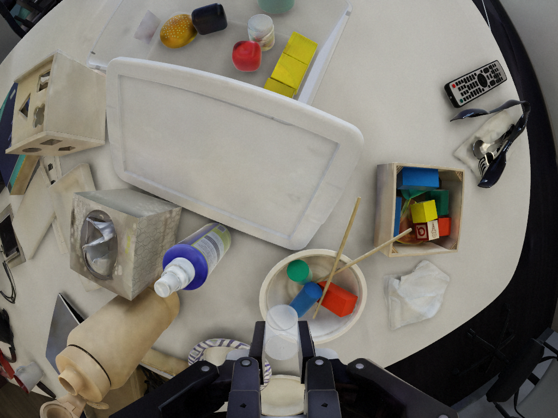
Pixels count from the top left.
Q1. For my depth test, please say which of the grey box at (x=104, y=224) and the yellow block at (x=290, y=67) is the farther object. Tell me briefly.
A1. Looks like the yellow block.

Q2. How far is the black toy at (x=203, y=23) from me, looking through this camera? Tell me briefly.
A2. Looks like 11.2 in.

Q3. Could you estimate how far the white lid at (x=168, y=133) is from the camera? Tell me briefly.
A3. The white lid at (x=168, y=133) sits about 10.9 in away.

Q4. What distance separates the surface at (x=296, y=144) from the camera? Tell me briefly.
A4. 10.0 in or so.

